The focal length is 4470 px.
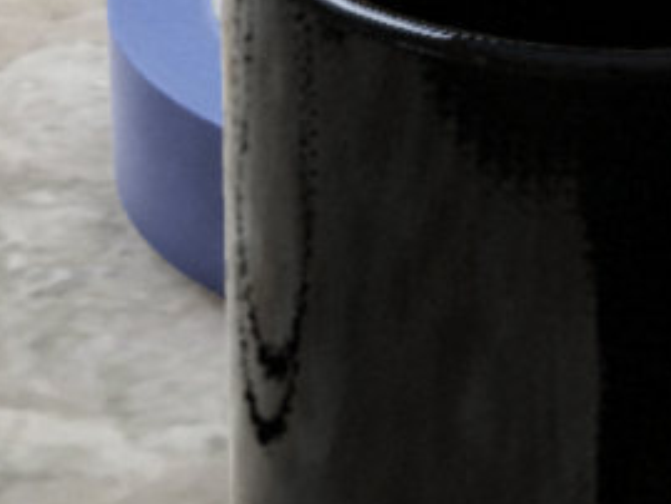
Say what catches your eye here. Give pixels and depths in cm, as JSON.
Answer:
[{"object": "black mug", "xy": [584, 430], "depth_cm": 44.8}]

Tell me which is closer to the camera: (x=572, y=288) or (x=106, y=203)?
(x=572, y=288)

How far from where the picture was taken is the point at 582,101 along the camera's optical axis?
1.412 ft

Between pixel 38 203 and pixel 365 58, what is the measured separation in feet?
0.57

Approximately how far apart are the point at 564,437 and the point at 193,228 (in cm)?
14.0

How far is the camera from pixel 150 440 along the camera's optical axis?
0.55 m

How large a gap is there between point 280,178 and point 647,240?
4.1 centimetres

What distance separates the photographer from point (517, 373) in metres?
0.45

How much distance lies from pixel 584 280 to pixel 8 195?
182mm

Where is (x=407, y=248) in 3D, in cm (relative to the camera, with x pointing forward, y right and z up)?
(44.5, 0.7, 0.0)

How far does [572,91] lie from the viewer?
43.0 cm

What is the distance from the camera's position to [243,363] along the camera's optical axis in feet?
1.56

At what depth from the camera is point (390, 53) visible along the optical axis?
17.16 inches

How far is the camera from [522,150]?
0.43m

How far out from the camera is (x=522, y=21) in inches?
20.14

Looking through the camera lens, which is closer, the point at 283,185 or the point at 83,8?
the point at 283,185

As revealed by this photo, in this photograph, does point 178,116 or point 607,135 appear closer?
point 607,135

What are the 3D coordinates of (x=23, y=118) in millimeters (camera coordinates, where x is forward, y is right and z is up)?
(628, -44, 19)
